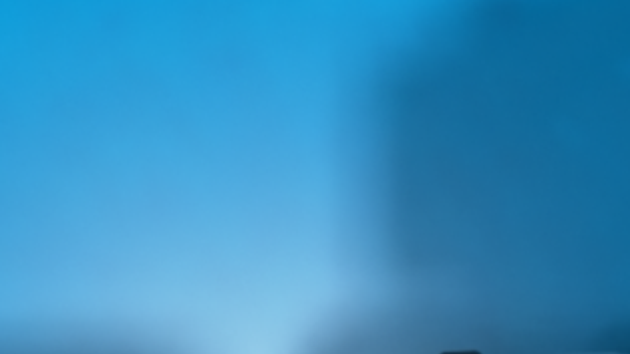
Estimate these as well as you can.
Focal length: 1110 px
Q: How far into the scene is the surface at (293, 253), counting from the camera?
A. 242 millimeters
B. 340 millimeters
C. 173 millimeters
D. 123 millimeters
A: D
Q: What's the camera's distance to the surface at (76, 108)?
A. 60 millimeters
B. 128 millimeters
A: B
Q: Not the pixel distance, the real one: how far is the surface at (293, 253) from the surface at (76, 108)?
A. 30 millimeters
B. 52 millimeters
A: A
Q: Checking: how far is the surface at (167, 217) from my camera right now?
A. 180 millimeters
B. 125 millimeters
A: B
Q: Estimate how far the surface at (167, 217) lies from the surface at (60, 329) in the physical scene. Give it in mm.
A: 17 millimeters
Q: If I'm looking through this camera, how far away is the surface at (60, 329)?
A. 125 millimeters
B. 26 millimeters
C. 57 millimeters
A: A
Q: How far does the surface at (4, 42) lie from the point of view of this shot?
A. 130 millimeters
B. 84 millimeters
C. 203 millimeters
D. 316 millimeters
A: A
